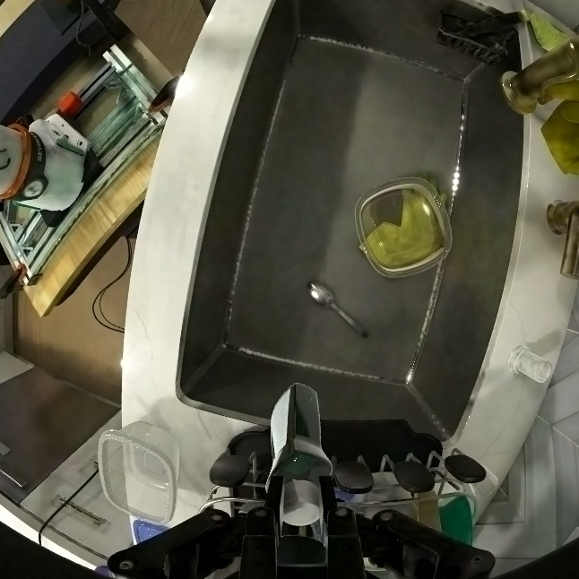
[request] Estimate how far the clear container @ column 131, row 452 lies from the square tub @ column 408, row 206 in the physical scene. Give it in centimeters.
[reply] 64.1 centimeters
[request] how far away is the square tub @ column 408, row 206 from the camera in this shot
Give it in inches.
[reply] 21.6 inches
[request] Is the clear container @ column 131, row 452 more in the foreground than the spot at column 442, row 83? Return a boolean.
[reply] true
